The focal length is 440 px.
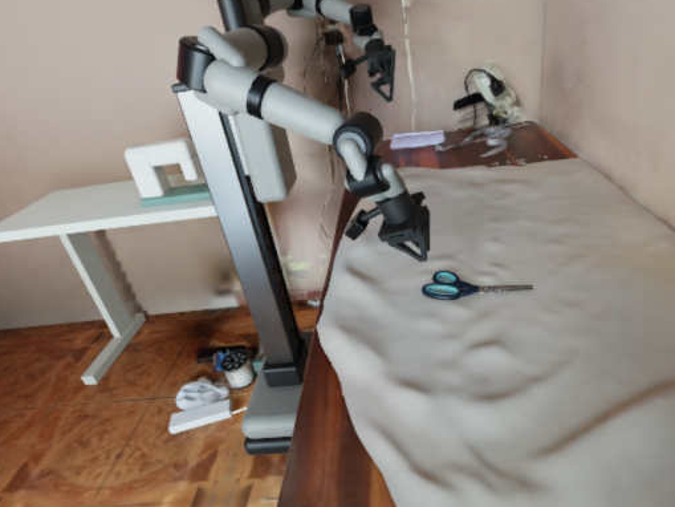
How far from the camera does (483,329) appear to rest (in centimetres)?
72.8

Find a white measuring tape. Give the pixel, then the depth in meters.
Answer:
(495, 133), 1.662 meters

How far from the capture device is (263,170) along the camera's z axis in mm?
1172

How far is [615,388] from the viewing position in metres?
0.580

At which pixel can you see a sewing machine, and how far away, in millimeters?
(149, 179), 1681 millimeters

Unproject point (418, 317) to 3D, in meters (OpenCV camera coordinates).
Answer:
(0.148, 0.117, 0.787)

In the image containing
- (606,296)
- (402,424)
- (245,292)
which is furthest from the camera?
(245,292)

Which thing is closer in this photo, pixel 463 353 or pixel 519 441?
pixel 519 441

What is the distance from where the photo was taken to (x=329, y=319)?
2.738 feet

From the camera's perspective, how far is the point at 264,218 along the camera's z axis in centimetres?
136.8

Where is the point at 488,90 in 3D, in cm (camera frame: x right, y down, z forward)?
(59.2, -63.6, 166.1)

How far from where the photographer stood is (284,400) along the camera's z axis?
1.524m

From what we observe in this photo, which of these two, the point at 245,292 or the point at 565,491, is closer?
the point at 565,491

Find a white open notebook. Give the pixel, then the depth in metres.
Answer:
(398, 144), 1.687 metres

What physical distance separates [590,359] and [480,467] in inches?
10.01

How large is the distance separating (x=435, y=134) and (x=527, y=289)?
3.454 ft

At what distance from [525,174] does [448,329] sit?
0.741 metres

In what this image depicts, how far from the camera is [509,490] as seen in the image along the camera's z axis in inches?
19.18

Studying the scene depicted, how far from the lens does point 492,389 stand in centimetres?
61.7

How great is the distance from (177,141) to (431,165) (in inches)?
36.16
